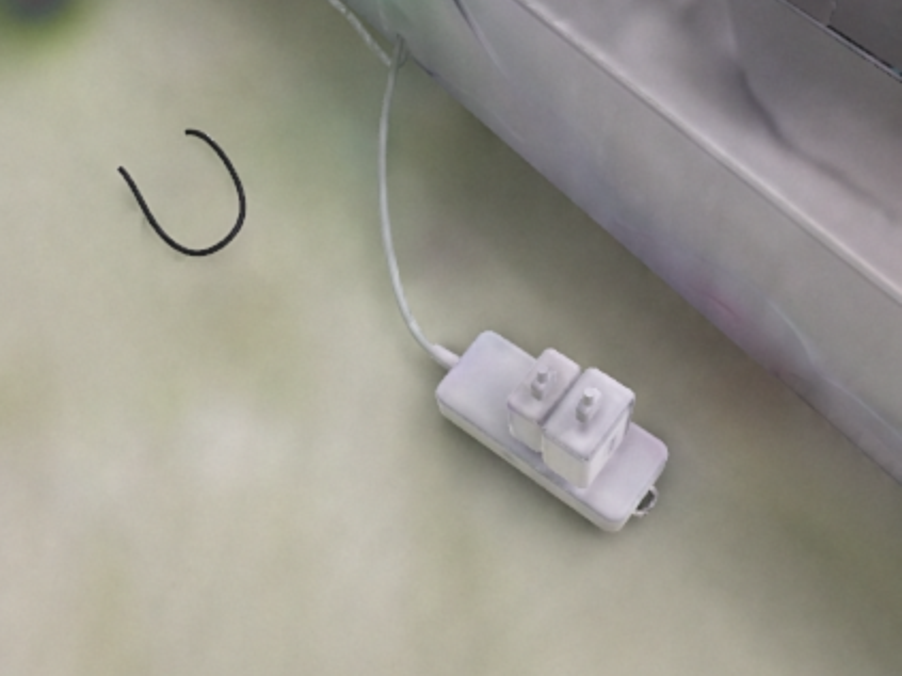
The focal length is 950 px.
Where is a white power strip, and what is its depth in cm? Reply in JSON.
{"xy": [630, 470], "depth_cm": 47.4}
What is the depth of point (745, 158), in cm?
41.1
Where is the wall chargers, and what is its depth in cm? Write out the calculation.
Location: (542, 416)
Opposite edges: (520, 379), (615, 447)
Span in the image = √((615 - 520)² + (447 - 379)²) = 117 px
Physical span ≈ 5.7 cm
Depth = focal length × physical span / span in the image = 950 × 5.7 / 117 = 46.3 cm
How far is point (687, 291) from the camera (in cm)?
52.8
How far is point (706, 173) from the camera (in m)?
0.433
